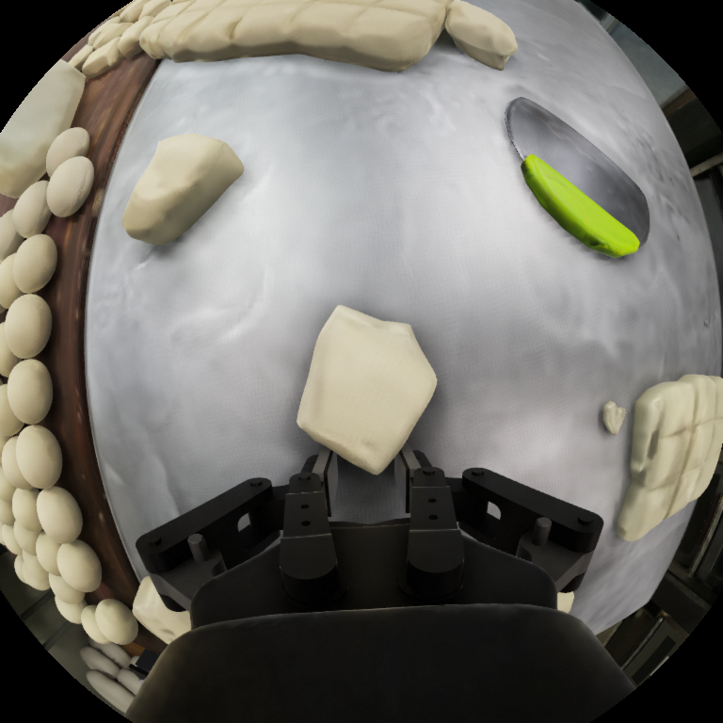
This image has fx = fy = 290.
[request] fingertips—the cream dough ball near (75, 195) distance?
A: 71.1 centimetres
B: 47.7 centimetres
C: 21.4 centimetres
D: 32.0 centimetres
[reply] D
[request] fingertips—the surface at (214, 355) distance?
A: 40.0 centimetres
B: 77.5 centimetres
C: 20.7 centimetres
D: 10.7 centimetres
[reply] D
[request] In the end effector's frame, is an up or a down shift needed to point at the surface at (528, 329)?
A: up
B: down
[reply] A
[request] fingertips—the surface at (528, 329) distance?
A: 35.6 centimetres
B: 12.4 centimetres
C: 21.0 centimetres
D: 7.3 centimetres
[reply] B
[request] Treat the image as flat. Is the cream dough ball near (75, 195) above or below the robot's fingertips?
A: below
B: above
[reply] B
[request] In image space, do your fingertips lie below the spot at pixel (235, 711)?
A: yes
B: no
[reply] B
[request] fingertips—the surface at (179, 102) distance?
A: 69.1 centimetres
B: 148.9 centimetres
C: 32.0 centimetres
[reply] C
